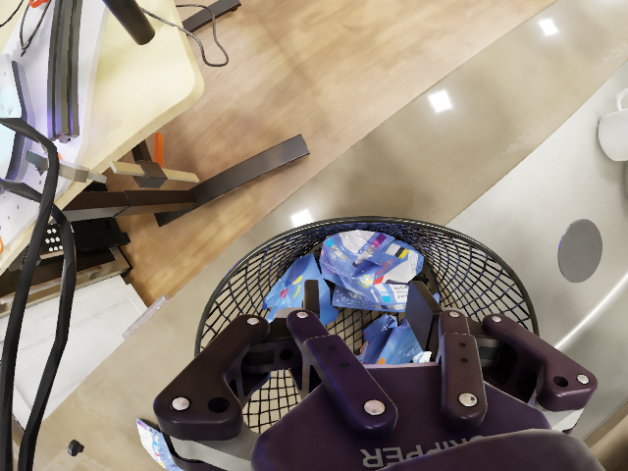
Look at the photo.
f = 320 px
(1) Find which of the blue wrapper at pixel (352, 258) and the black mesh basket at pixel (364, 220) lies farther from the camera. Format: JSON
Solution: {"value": "blue wrapper"}
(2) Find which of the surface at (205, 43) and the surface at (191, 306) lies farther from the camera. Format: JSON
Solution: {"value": "surface at (205, 43)"}
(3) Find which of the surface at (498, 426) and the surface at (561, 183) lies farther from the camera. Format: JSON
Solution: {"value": "surface at (561, 183)"}
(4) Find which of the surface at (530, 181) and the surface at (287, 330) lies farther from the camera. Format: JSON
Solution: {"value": "surface at (530, 181)"}
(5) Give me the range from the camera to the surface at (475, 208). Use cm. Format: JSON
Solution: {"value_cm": 43.9}
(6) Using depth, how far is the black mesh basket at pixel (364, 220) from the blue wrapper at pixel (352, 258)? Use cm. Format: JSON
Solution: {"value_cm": 6.4}
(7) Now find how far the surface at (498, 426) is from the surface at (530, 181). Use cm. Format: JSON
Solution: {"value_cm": 48.2}
